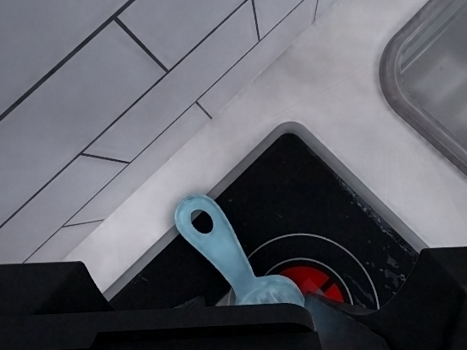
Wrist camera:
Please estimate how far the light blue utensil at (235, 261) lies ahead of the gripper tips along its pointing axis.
~0.8 inches
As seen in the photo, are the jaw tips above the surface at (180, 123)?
no
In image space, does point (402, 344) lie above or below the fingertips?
below
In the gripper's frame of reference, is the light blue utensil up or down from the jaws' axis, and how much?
0.4 inches up
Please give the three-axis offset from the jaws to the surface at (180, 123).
1.6 inches left, then 3.4 inches up, then 1.9 inches forward
